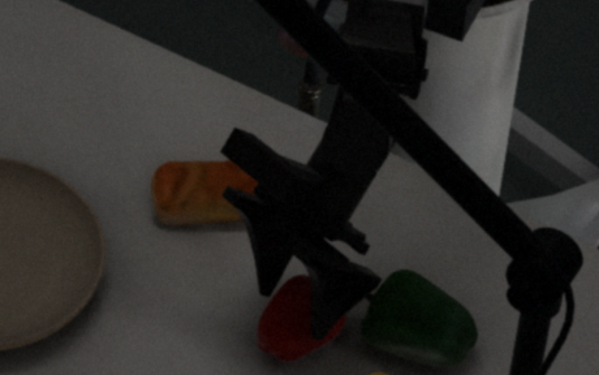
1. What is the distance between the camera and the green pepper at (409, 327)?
305 centimetres
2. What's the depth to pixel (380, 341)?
307 centimetres
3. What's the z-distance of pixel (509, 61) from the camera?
362 centimetres
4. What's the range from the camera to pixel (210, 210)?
316 centimetres
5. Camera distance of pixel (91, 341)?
308 centimetres
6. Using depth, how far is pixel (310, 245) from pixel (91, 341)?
25 centimetres
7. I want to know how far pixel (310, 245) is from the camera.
295 centimetres
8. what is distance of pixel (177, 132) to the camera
325 centimetres
